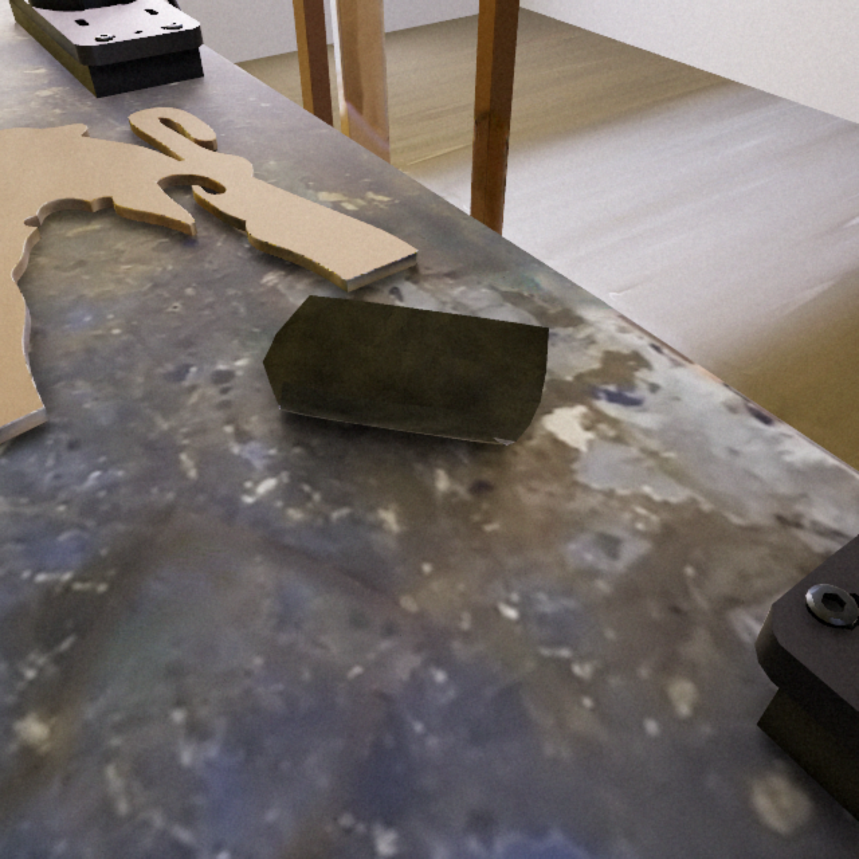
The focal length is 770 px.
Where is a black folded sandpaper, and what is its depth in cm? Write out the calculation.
Pixel: (360, 380)
Edges: (268, 349), (543, 388)
Apparent size = √((543 - 268)² + (388 - 349)²) = 278 px
True size ≈ 8.7 cm
Distance = focal length × true size / apparent size = 770 × 8.7 / 278 = 24.1 cm
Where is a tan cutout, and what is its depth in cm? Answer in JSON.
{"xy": [27, 184], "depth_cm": 33.3}
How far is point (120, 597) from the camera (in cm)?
18.4
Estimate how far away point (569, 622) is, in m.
0.18
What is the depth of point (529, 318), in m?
0.27
